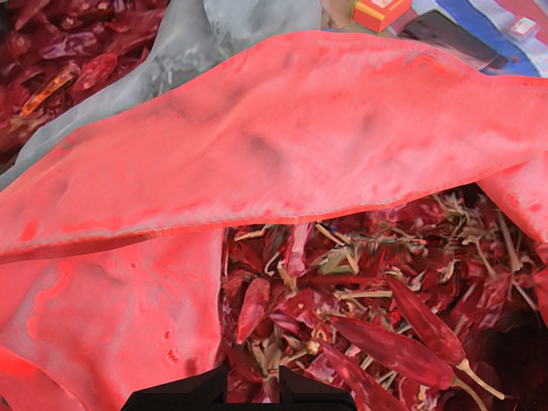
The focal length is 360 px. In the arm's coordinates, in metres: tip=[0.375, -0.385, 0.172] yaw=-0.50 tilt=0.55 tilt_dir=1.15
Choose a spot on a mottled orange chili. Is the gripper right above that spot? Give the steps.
Mottled orange chili: at (48, 89)
Spot straight below the gripper: (265, 383)
Gap right in the image ≈ -0.264 m
Gap up in the image ≈ 0.313 m
Image right, in the arm's axes = (cos(yaw), sin(yaw)) = (cos(-0.50), sin(-0.50)) = (0.878, -0.479)
Image up, in the arm's axes = (-sin(yaw), cos(yaw)) = (0.479, 0.878)
Move = gap right × image right + gap up × image up = -0.264 × (0.878, -0.479) + 0.313 × (0.479, 0.878) = (-0.082, 0.401) m
Target = tip + move = (0.375, -0.385) + (-0.082, 0.401) = (0.293, 0.016) m
Distance to move = √((-0.082)² + 0.401²) = 0.409 m
Lined up (within 0.02 m)? 0.409 ≥ 0.02, so no
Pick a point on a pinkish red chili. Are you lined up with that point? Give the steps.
Pinkish red chili: at (245, 328)
Spot straight below the gripper: (265, 383)
Gap right in the image ≈ -0.015 m
Gap up in the image ≈ 0.038 m
Image right, in the arm's axes = (cos(yaw), sin(yaw)) = (cos(-0.50), sin(-0.50)) = (0.878, -0.479)
Image up, in the arm's axes = (-sin(yaw), cos(yaw)) = (0.479, 0.878)
Move = gap right × image right + gap up × image up = -0.015 × (0.878, -0.479) + 0.038 × (0.479, 0.878) = (0.005, 0.041) m
Target = tip + move = (0.375, -0.385) + (0.005, 0.041) = (0.380, -0.344) m
Distance to move = √(0.005² + 0.041²) = 0.041 m
Lined up (within 0.02 m)? 0.041 ≥ 0.02, so no
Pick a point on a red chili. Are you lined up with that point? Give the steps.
Red chili: at (375, 399)
Spot straight below the gripper: (265, 383)
Gap right in the image ≈ 0.081 m
Gap up in the image ≈ -0.010 m
Image right, in the arm's axes = (cos(yaw), sin(yaw)) = (cos(-0.50), sin(-0.50)) = (0.878, -0.479)
Image up, in the arm's axes = (-sin(yaw), cos(yaw)) = (0.479, 0.878)
Move = gap right × image right + gap up × image up = 0.081 × (0.878, -0.479) + (-0.010) × (0.479, 0.878) = (0.066, -0.048) m
Target = tip + move = (0.375, -0.385) + (0.066, -0.048) = (0.441, -0.433) m
Distance to move = √(0.066² + (-0.048)²) = 0.082 m
Lined up (within 0.02 m)? 0.082 ≥ 0.02, so no
